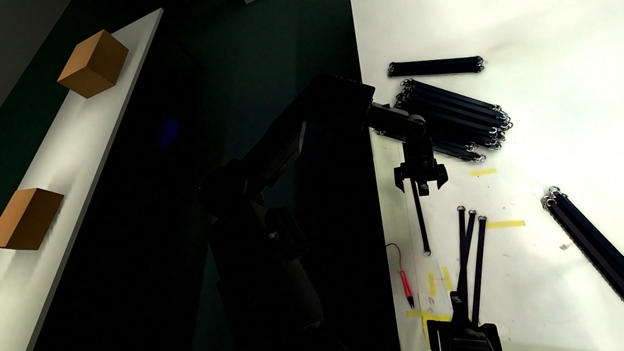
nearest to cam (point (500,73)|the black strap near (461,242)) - The black strap near (461,242)
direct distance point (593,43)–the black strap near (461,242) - 88.9 centimetres
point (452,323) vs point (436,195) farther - Point (436,195)
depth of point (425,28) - 122.4 centimetres
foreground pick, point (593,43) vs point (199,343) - Point (593,43)
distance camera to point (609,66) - 85.9 centimetres
